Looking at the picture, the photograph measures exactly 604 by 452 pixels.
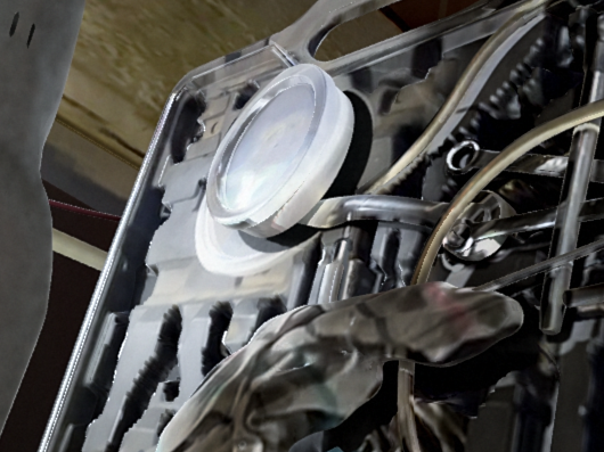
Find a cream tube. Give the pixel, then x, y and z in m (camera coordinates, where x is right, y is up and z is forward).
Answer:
(582, 116), at (0.109, 0.043, 0.316)

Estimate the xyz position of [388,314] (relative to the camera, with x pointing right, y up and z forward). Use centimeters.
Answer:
(3.5, -3.7, 32.9)

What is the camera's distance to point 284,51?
0.522m

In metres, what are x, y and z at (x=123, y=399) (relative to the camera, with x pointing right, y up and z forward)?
(-0.110, -0.107, 0.487)

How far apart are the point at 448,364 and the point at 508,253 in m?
0.056

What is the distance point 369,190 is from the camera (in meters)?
0.412

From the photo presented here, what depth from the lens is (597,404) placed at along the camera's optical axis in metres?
0.287

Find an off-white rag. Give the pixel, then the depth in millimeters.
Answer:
[293, 384], 334 millimeters

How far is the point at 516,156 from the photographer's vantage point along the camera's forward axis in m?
0.335

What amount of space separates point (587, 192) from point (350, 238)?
0.125 meters

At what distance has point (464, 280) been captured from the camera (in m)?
0.348

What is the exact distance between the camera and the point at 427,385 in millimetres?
348

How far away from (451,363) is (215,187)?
0.665ft

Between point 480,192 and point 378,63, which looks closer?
point 480,192

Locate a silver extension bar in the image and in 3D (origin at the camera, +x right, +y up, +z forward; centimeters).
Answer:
(579, 151), at (10.9, 2.9, 31.8)

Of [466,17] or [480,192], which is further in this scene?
[466,17]

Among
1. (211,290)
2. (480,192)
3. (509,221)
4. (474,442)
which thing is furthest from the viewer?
(211,290)

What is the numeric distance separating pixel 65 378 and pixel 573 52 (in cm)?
36.9

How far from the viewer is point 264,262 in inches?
17.72

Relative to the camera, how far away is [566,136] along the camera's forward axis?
1.160 feet
